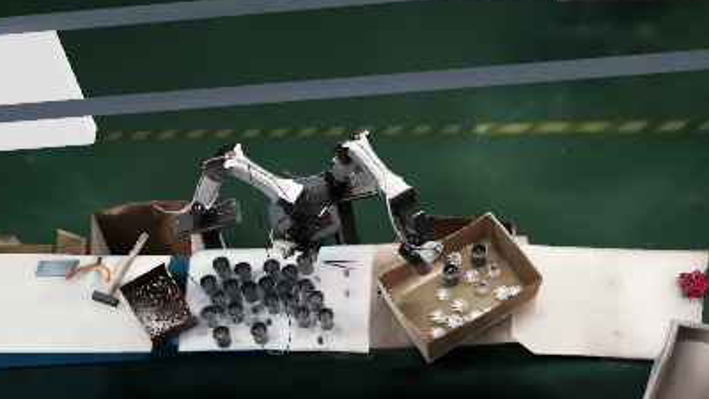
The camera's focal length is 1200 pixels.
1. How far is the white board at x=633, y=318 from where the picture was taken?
360 cm
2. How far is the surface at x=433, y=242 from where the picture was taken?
347 cm
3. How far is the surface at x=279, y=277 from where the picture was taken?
381 cm
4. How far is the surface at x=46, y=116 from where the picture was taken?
267 cm
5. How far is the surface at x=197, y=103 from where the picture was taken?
264 cm
